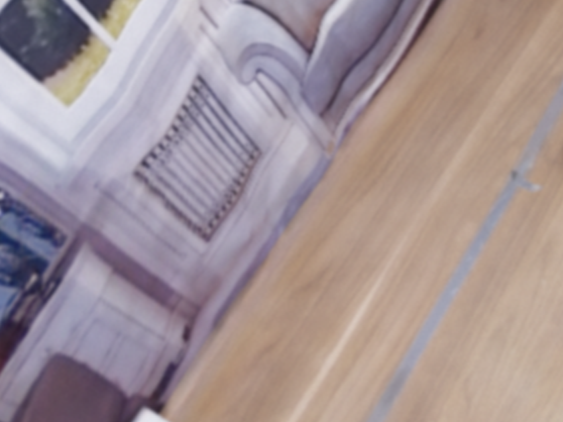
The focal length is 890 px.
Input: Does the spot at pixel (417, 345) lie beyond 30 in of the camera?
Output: yes
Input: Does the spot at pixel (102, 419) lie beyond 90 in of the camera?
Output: no
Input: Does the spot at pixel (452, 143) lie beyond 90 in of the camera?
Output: no
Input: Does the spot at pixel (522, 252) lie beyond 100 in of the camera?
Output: no
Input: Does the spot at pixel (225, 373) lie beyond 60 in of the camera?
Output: no
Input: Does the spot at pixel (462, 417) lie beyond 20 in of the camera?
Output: yes
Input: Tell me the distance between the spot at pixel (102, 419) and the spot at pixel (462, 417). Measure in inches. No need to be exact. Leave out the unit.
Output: 17
